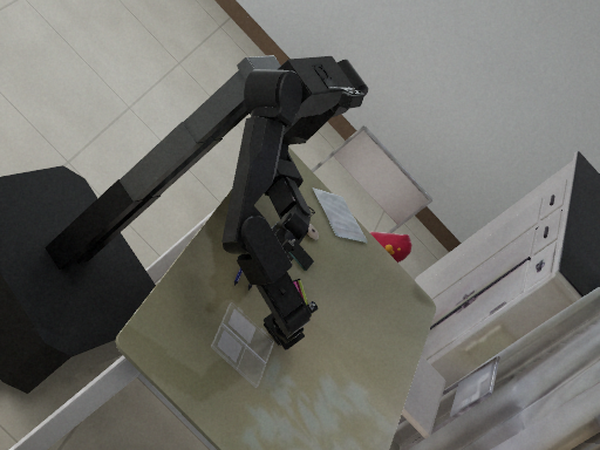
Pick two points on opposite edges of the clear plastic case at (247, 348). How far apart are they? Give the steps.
Physical span: about 16.3 cm
Edge pixels: (220, 323), (265, 364)
Span in pixels = sqrt((265 - 220)^2 + (364 - 323)^2) = 61 px
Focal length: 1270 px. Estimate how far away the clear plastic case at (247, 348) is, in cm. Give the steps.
Depth = focal length * physical span / span in pixels = 1270 * 16.3 / 61 = 339.4 cm
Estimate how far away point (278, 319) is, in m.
3.201
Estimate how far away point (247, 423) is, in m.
3.129
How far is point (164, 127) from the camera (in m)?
5.218
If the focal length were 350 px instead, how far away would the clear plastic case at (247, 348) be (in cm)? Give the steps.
Depth = focal length * physical span / span in pixels = 350 * 16.3 / 61 = 93.5 cm
